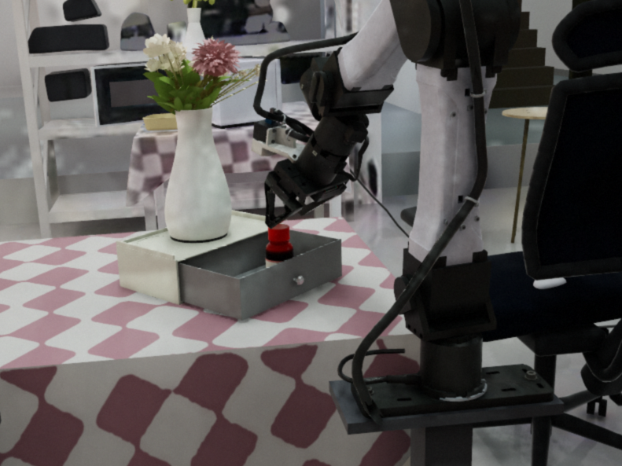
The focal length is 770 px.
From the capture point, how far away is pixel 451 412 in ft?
2.585

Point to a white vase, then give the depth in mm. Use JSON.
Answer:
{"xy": [193, 180], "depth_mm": 1169}

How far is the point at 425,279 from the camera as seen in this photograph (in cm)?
78.1

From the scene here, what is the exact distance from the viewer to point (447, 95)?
0.715 metres

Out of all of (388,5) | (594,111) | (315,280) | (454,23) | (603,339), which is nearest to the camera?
(454,23)

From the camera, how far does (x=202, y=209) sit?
1.174m

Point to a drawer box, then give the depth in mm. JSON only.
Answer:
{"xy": [173, 268], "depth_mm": 1114}

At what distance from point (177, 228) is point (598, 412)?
1.626 meters

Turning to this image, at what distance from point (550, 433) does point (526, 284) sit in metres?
0.419

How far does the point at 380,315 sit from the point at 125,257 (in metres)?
0.406

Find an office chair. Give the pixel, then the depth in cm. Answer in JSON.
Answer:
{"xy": [605, 157], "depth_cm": 169.2}

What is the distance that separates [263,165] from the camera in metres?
2.990

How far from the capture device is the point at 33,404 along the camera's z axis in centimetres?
94.6

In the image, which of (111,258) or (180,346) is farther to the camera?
(111,258)

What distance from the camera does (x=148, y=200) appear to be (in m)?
2.983

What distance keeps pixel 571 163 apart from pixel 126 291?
101.3cm

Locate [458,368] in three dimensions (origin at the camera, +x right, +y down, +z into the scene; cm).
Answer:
(14.7, 13.5, 78.4)

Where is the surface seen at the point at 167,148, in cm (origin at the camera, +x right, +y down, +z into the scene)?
(-55.3, -32.3, 292.6)

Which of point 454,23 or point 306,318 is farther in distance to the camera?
point 306,318

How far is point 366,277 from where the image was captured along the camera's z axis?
122.7cm
